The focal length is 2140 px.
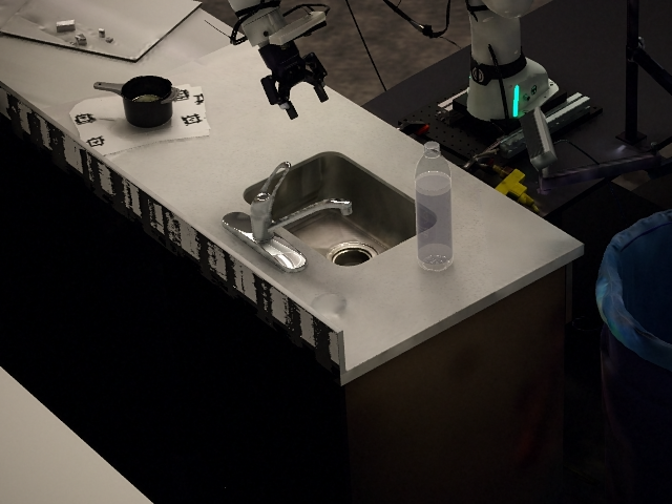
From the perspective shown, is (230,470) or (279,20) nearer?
(279,20)

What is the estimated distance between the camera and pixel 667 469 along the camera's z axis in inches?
169.10

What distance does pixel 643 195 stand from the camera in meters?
5.81

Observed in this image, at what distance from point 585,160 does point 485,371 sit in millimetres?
724

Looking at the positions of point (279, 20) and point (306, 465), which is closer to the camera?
point (279, 20)

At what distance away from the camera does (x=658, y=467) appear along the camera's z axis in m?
4.31

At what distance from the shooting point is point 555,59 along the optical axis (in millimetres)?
5213

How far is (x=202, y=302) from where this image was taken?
481.8 cm

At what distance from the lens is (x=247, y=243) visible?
14.451 ft

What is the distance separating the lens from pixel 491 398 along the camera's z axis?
14.439 ft

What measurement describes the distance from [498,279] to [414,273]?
0.17 m

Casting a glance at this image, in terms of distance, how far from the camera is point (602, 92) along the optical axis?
507.7 centimetres

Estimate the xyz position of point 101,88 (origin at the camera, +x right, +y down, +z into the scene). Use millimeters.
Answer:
(-527, -367, 4804)

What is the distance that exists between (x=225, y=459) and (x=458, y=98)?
1.01 metres

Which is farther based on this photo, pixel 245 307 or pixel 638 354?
pixel 245 307

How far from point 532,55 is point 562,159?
466mm

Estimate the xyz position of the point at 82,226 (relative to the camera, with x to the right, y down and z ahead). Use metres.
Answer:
(-0.565, -0.057, 4.765)
